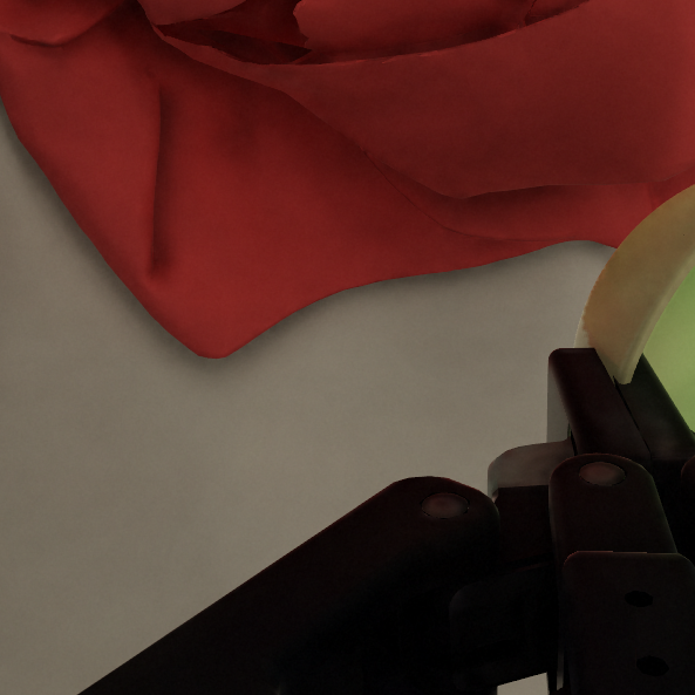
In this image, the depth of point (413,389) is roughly 32.8 centimetres.
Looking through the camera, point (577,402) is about 14.7 centimetres away.
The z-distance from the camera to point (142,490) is 32.8 centimetres.
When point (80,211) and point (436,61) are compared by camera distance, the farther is point (80,211).
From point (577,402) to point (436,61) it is 10.6 centimetres.
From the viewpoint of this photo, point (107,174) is 27.2 centimetres away.
